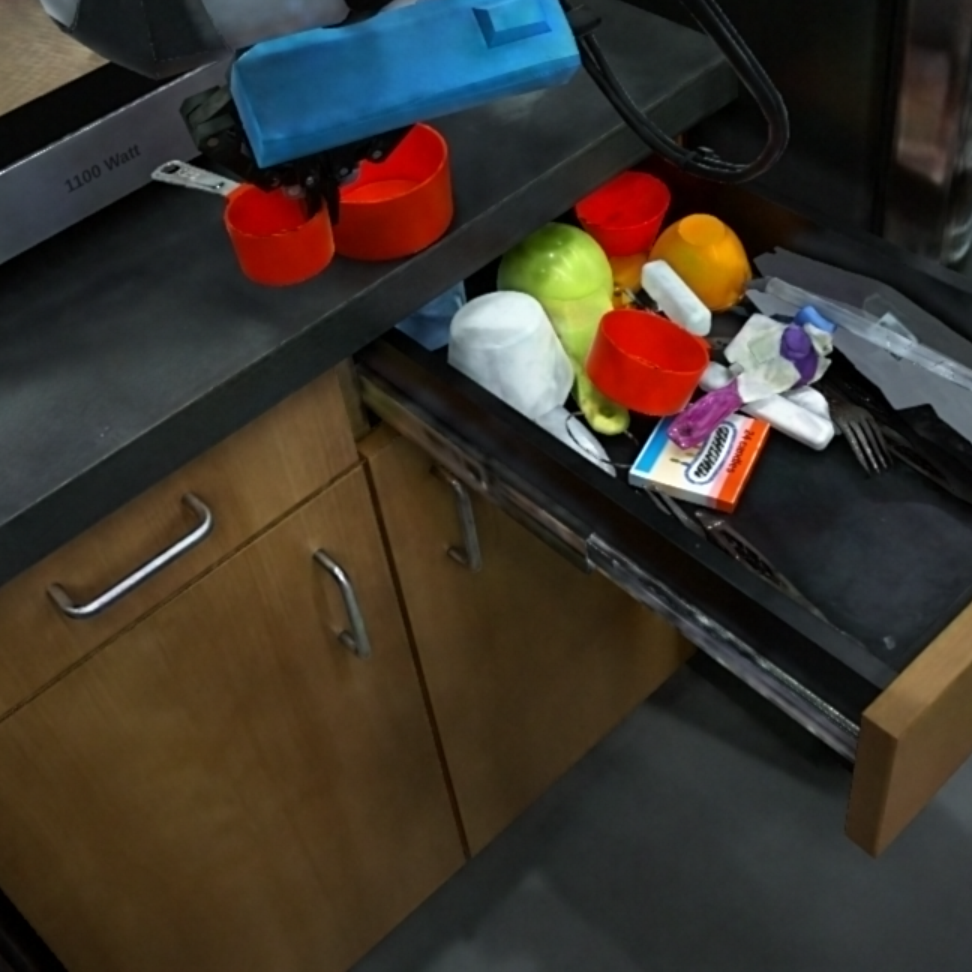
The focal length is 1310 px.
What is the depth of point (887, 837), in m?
0.651
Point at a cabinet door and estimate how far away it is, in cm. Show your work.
Position in the image: (243, 710)
Opposite edges: (40, 938), (415, 669)
Apparent span = √((415 - 40)² + (938 - 669)²) = 462 px
Actual span ≈ 34.0 cm
Distance from the camera = focal length × actual span / apparent span = 1310 × 34.0 / 462 = 96.4 cm
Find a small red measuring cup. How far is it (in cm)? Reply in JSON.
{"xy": [290, 255], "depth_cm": 67.1}
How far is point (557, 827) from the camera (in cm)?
143.0
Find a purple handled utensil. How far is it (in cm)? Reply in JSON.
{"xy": [780, 365], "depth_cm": 82.3}
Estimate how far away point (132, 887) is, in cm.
96.0
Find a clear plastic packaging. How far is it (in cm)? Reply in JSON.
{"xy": [923, 356], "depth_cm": 80.4}
